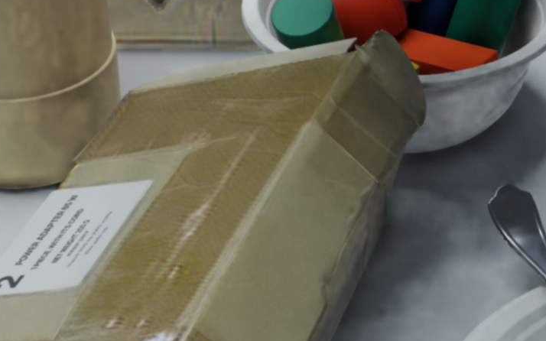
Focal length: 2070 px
d(the spot at (451, 209), the spot at (290, 1)) (cm): 12.4
the spot at (378, 125)–the long brown cardboard box @ (113, 334) distance (cm): 17.5
the spot at (304, 125) ↔ the spot at (419, 224) distance (cm): 11.7
the spot at (451, 209) depth (cm): 94.6
depth at the long brown cardboard box @ (113, 334) (cm): 75.1
